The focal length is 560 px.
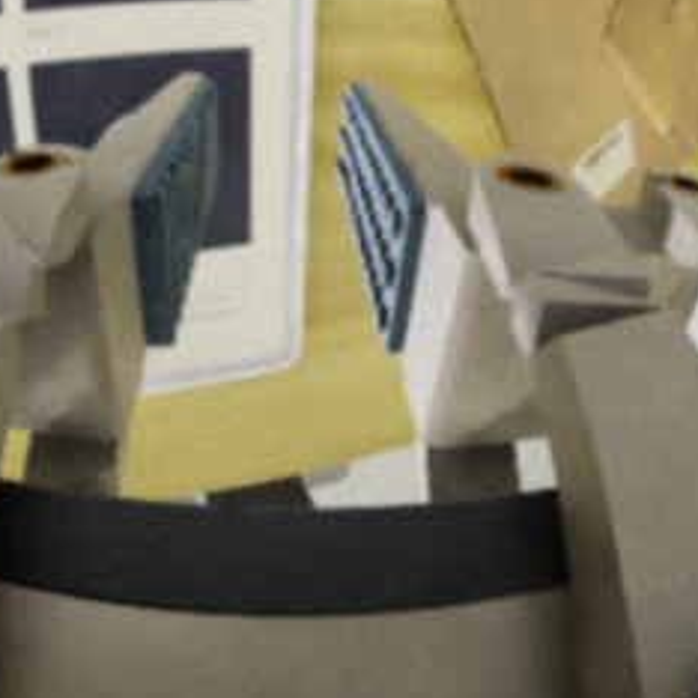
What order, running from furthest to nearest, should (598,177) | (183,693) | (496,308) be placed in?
(598,177)
(496,308)
(183,693)

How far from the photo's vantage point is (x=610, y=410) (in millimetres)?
22

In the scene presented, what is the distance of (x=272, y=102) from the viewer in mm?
147

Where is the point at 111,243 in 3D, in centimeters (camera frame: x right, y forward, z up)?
(-2.0, 4.4, 0.8)

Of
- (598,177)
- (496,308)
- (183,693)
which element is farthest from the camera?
(598,177)

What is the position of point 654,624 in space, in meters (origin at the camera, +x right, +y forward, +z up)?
(0.009, 0.015, -0.009)

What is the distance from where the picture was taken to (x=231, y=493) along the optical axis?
0.644m

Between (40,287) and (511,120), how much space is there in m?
0.203

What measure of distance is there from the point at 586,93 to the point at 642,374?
226mm

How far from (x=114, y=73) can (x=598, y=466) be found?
0.145 meters

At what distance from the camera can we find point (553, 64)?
0.188 m

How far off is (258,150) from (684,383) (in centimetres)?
15.0

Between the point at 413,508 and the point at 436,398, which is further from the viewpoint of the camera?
the point at 436,398

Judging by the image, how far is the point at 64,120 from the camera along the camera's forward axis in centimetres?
12.5

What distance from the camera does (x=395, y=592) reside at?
2.1 centimetres

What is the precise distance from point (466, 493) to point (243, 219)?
0.134m

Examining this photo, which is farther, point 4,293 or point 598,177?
point 598,177

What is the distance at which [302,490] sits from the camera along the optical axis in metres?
0.662

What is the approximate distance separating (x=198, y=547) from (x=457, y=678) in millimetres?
11

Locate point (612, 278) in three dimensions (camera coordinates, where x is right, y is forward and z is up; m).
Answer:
(0.016, 0.031, 0.003)

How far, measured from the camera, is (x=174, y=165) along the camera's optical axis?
0.055 metres

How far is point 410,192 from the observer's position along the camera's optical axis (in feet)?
0.177

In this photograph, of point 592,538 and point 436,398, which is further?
point 436,398
